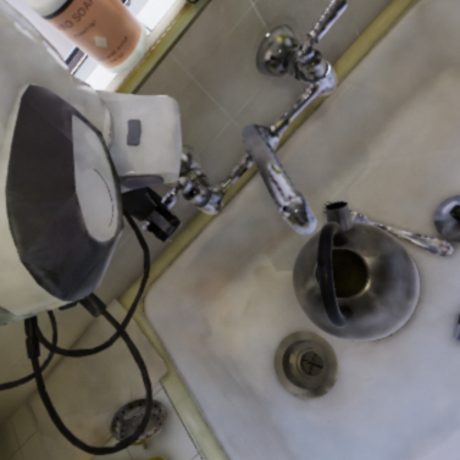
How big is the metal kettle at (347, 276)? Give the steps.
Actual size ≈ 19.2 cm
Opposite edges: (303, 244), (409, 320)
Apparent size = √((409 − 303)² + (320 − 244)²) = 130 px
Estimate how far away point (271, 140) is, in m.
0.498
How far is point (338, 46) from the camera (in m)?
0.613
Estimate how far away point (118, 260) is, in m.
0.660
